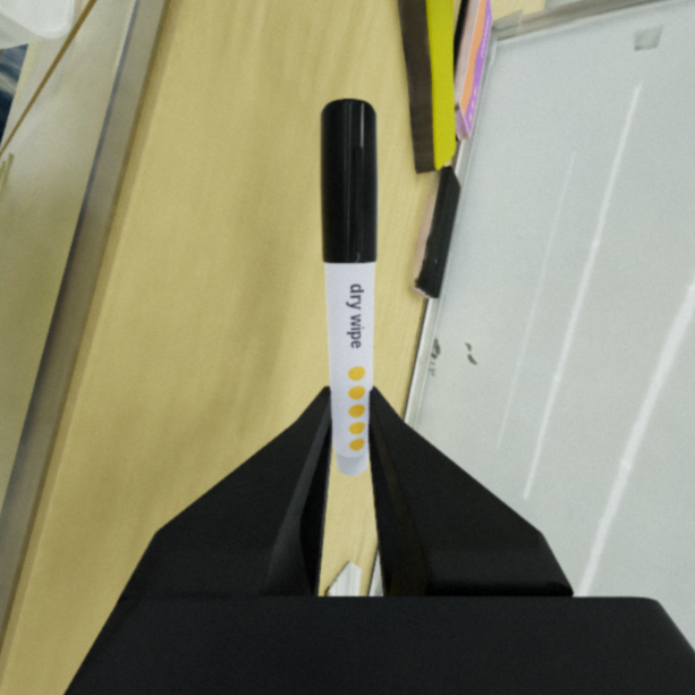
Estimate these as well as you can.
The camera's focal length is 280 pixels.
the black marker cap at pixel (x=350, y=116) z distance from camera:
7 cm.
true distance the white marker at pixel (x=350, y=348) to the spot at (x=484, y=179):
33 cm.
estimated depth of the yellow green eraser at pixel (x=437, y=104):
21 cm.
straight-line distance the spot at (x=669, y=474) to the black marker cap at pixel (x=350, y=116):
37 cm.
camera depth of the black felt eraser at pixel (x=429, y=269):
27 cm.
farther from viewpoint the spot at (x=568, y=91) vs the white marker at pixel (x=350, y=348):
The spot at (x=568, y=91).
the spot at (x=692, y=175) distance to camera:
24 cm.
